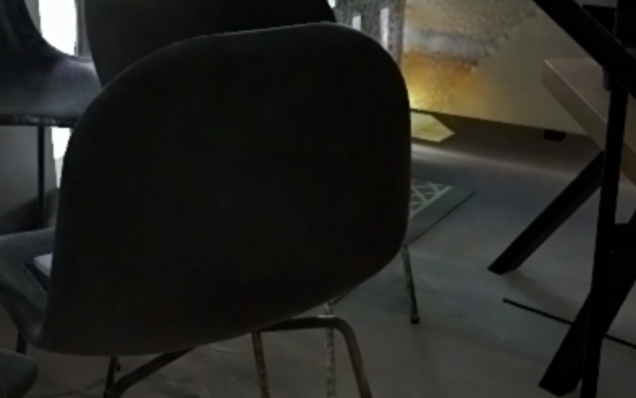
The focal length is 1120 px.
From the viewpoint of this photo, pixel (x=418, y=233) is 263.7 cm away.
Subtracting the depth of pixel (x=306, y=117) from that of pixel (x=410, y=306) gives 108.0 cm.
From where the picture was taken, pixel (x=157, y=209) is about 110.7 cm away.
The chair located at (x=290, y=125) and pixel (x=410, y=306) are 114.4 cm apart.
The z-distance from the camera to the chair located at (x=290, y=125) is 113.6 cm.
